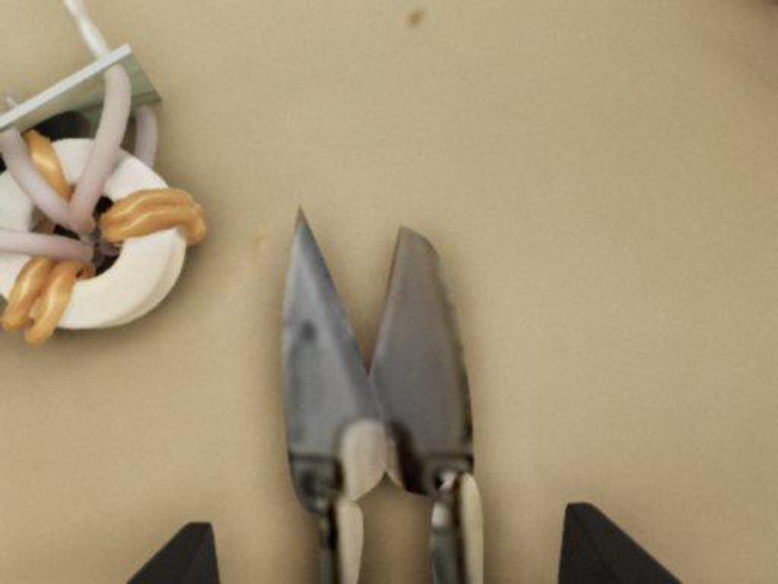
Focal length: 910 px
Prompt: Camera frame question: should the TCP go up or down to point at the choke at x=56, y=158?
Response: up

Prompt: Question for the scene: gripper goes 1.3 cm ahead in its facing direction — is the choke at x=56, y=158 still beyond it?
Response: Yes.

Prompt: In which direction and by how much should the end effector translate sideways to align with the choke at x=56, y=158 in cm? A rough figure will do.
Response: left 4

Prompt: How far off is the snips at x=417, y=423 from the fingertips in each gripper direction in cm? A rough figure will do.
Response: right 0, up 1, forward 2

Prompt: does the gripper's pointing line pass within 2 cm of the spot at x=538, y=169
Response: No.

Prompt: Would the hand remain short of the spot at x=538, y=169 following a 6 cm forward move along its axis?
Response: No.

Prompt: Where's the spot at x=44, y=23 relative to the claw, left or right?
Response: left

Prompt: how much to move the arm left or right and up or down so it lines up with the spot at x=717, y=17
(Unit: cm) A rough figure will do.
Response: right 5, up 5

